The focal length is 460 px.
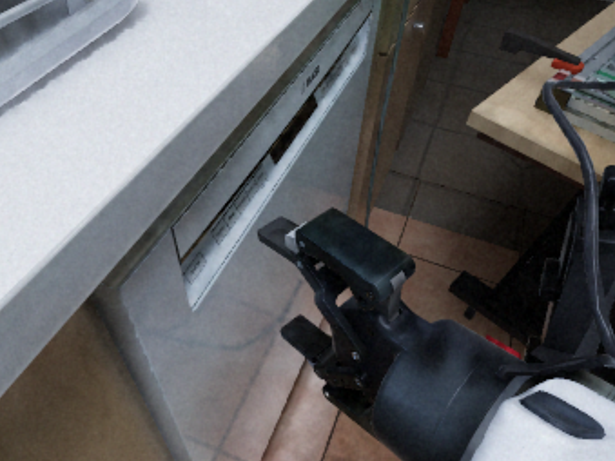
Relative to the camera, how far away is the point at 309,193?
2.031 feet

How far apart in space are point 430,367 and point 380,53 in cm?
74.2

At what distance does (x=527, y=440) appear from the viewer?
0.14 meters

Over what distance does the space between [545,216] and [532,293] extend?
590 millimetres

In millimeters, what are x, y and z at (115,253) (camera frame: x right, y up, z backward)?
(-95, -11, -227)

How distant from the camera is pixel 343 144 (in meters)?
0.73

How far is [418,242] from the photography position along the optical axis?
1483 mm

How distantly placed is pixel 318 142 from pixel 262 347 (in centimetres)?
29.0

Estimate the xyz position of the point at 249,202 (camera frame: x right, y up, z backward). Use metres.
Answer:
(-0.056, 0.028, -0.441)

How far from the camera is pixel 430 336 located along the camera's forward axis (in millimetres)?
225

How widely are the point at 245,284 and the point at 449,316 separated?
3.157 ft

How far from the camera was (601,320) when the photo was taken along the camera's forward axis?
165 mm

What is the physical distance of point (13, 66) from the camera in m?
0.25

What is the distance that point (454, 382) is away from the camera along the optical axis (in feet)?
0.68

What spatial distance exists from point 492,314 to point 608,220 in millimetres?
1062

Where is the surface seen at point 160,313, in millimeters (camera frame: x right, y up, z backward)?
(-102, -56, -320)

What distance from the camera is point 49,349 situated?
0.26 meters

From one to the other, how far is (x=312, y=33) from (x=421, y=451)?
33.4 cm
